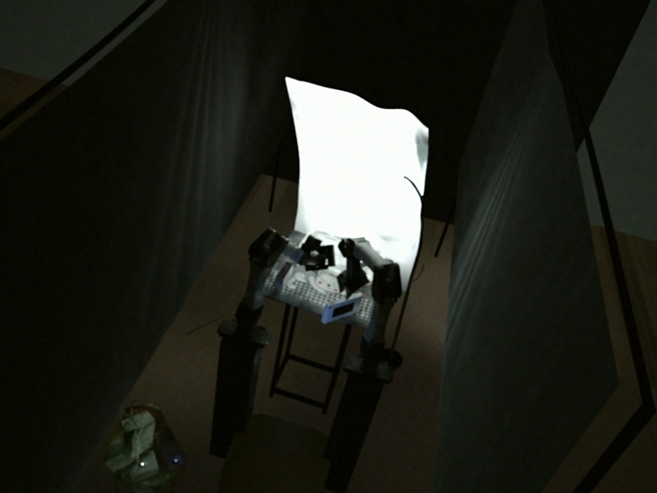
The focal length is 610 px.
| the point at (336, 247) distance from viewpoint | 2.90 metres |
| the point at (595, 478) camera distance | 1.04 metres |
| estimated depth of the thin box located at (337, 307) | 2.48 metres |
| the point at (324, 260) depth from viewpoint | 2.54 metres |
